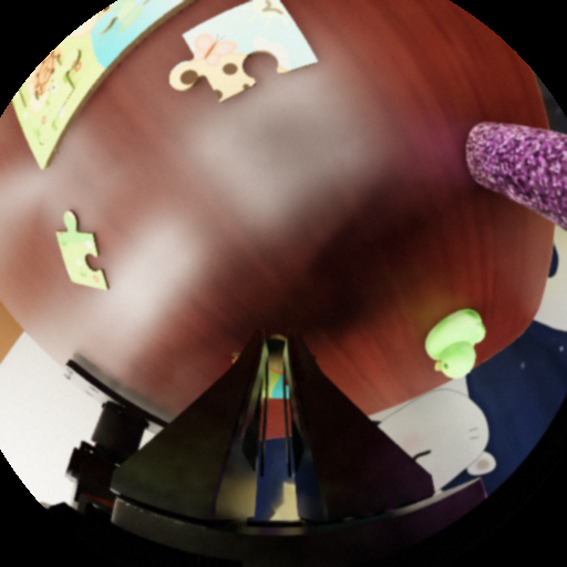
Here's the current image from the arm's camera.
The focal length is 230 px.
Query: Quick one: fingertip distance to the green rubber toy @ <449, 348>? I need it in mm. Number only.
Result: 121
